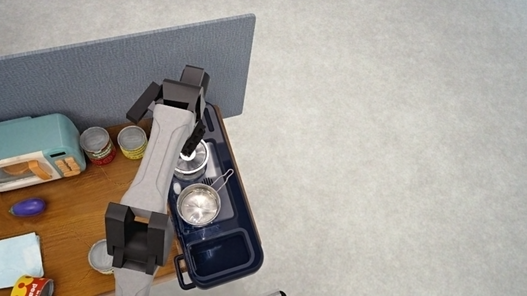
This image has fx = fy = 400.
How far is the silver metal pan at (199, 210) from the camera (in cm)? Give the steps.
Physical size ≈ 8.6 cm
Edges: (202, 183), (216, 217)
Apparent size = √((216 - 202)² + (217 - 183)²) = 37 px
Depth = focal length · physical size / apparent size = 400 · 8.6 / 37 = 93.0 cm
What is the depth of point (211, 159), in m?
1.011
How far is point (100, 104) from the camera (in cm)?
97.5
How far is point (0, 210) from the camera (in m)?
0.937
